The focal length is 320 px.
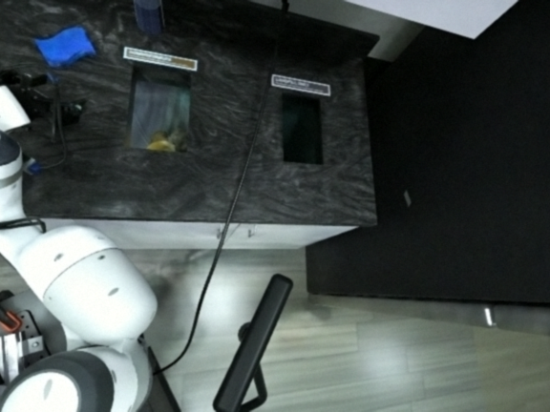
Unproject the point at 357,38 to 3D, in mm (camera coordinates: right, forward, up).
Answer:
(271, 1013, 545)

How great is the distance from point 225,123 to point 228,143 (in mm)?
61

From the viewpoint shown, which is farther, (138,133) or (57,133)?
(138,133)

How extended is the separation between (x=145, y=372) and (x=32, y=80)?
2.098 ft

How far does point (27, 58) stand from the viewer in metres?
0.835

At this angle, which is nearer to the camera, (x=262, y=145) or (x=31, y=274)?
(x=31, y=274)

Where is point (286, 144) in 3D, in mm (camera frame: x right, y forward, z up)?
(61, 1467, 284)

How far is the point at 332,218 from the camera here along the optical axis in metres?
0.932

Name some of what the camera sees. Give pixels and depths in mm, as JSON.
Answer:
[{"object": "blue sponge", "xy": [74, 38], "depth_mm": 851}]

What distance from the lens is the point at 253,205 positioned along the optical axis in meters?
0.884

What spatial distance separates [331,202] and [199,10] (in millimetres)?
668

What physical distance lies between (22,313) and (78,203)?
11.15 inches

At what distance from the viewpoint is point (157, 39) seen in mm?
929

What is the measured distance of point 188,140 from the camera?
883 mm

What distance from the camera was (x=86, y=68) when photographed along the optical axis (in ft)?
2.833

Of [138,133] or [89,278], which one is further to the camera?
[138,133]

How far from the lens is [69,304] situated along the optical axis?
0.427 metres

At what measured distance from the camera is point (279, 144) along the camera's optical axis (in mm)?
946
